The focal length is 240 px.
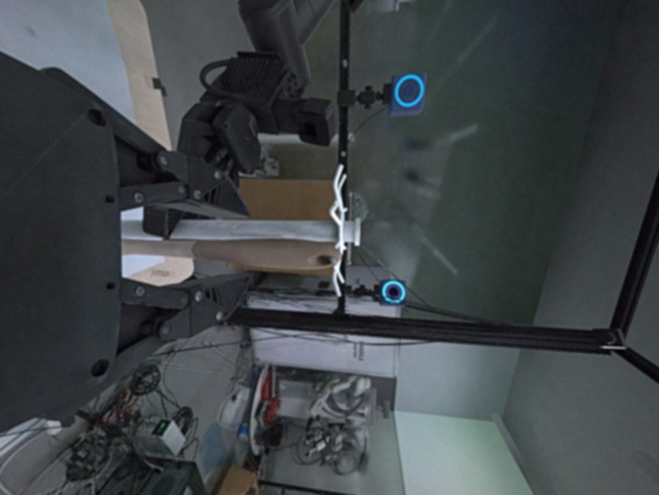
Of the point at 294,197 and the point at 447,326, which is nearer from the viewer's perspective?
the point at 447,326

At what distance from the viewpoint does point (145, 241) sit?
0.653ft

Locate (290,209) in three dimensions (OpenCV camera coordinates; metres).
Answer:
(-0.302, -0.298, 1.831)

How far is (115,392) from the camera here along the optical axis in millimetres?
1026

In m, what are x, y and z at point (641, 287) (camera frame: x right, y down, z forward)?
(1.310, 0.167, 0.988)

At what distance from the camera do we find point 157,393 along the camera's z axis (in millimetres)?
1277

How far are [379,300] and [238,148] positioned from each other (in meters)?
1.079

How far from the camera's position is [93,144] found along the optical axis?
0.063 metres

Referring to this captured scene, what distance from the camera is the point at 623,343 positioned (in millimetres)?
907

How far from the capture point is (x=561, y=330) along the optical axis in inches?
45.36

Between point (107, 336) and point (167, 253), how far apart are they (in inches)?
5.89

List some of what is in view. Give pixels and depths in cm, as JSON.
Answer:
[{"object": "white utensil stand", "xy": [322, 233], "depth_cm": 20.8}, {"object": "slotted spatula", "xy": [282, 258], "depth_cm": 17.5}]

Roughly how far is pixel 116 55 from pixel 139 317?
1.849 ft

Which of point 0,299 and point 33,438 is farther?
point 33,438

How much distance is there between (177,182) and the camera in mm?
111

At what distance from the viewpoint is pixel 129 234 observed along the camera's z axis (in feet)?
0.766

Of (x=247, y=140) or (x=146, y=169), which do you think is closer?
(x=146, y=169)
